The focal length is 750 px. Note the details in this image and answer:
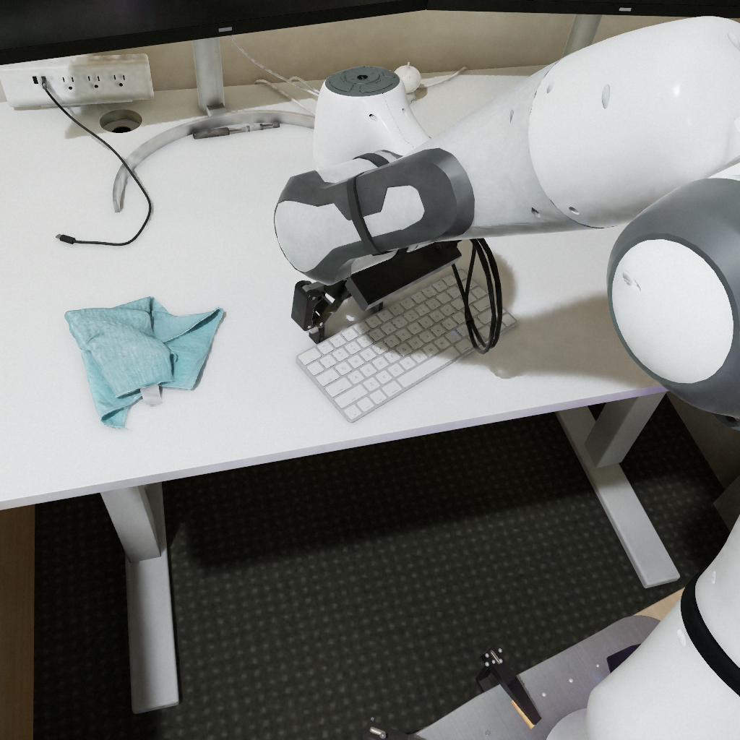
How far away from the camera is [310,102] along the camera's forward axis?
4.135 feet

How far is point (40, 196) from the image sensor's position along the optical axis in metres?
1.063

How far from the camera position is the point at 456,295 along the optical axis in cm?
99.6

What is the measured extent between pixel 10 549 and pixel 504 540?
1085 mm

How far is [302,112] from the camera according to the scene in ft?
4.069

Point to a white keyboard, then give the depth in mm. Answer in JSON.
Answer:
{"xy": [386, 353], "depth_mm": 928}

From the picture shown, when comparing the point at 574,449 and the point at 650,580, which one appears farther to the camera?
the point at 574,449

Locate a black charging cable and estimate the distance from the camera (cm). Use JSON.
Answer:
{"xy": [71, 241], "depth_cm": 100.4}

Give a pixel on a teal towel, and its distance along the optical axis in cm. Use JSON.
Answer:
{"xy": [161, 345], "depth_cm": 87.5}

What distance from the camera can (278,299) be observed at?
97.8cm

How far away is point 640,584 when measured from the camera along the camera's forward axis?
69.48 inches

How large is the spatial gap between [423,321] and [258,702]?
98.9 cm

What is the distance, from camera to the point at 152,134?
46.10 inches

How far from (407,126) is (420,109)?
0.640 meters

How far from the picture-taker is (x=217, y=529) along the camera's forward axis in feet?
5.789

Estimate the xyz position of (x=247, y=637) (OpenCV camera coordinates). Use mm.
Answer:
(-265, 579, 1616)

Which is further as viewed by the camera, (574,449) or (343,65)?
(574,449)

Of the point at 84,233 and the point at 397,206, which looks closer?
the point at 397,206

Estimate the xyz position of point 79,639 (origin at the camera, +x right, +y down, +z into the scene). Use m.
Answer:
(-0.618, 0.572, 1.586)

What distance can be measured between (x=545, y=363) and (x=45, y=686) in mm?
1243
